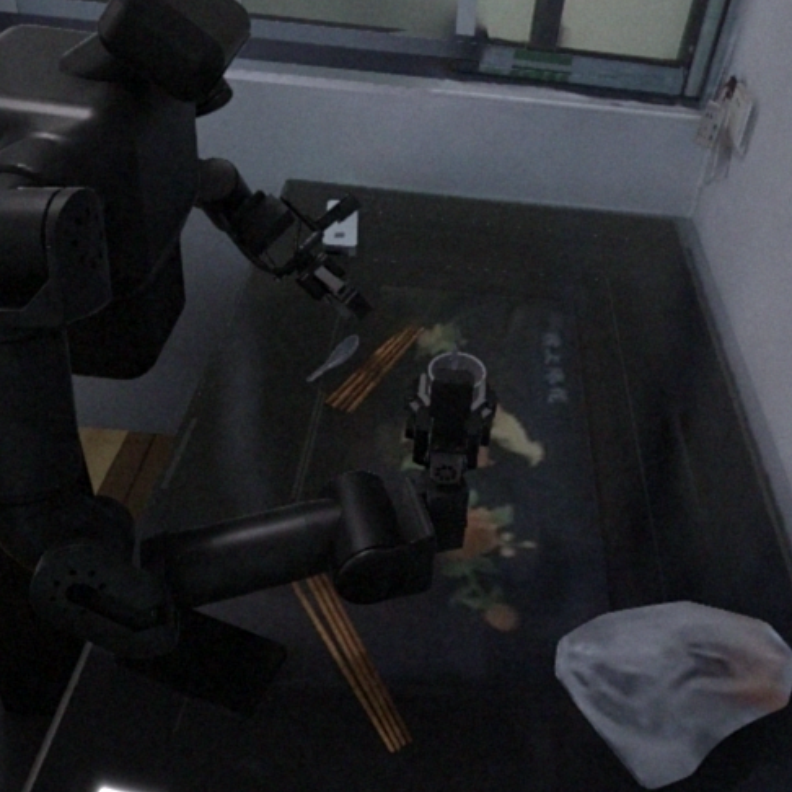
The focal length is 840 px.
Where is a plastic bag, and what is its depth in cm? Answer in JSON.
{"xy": [716, 657], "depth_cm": 94.6}
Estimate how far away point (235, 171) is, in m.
1.25
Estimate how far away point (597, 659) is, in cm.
95.5
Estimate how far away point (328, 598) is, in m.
1.00
